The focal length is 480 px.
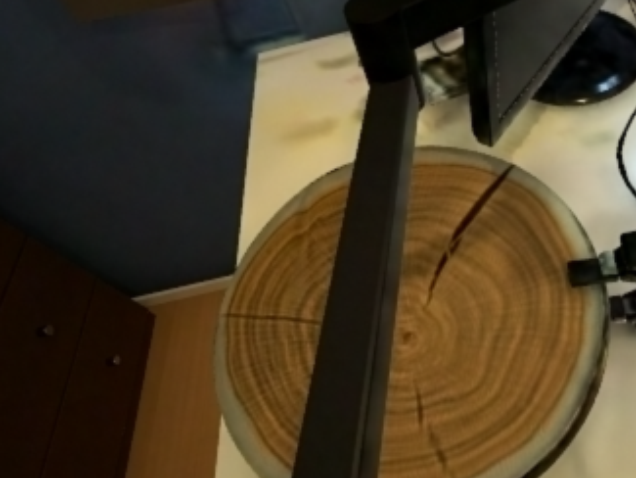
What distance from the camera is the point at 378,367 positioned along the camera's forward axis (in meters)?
0.152

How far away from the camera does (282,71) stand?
81.6 cm

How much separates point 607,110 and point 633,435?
394 millimetres

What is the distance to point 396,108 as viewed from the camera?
20.3 centimetres

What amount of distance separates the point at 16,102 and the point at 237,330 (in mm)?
773

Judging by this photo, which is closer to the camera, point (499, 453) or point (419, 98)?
point (419, 98)

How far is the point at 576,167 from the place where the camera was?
51.9 cm

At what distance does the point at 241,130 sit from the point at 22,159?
43.5 cm

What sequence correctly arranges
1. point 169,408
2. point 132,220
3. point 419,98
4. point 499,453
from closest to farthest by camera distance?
point 419,98
point 499,453
point 132,220
point 169,408

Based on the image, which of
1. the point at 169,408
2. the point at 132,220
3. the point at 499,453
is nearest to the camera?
the point at 499,453

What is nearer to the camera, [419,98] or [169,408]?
[419,98]

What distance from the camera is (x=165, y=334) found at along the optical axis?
157.3cm

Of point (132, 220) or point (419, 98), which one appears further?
point (132, 220)

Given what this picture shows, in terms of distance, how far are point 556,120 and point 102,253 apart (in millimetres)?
1216

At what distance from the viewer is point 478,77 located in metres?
0.389

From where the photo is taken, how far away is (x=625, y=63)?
0.554 meters

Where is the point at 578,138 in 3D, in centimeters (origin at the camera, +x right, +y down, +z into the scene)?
(32.7, -12.7, 53.9)

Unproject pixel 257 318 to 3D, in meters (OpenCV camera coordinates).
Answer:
(-0.049, 0.072, 0.473)

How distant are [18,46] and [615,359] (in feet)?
3.277

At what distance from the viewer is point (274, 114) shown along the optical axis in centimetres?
76.2

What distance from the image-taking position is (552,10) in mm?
419

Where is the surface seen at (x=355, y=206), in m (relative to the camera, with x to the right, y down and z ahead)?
(0.016, -0.013, 0.182)

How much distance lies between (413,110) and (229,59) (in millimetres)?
770
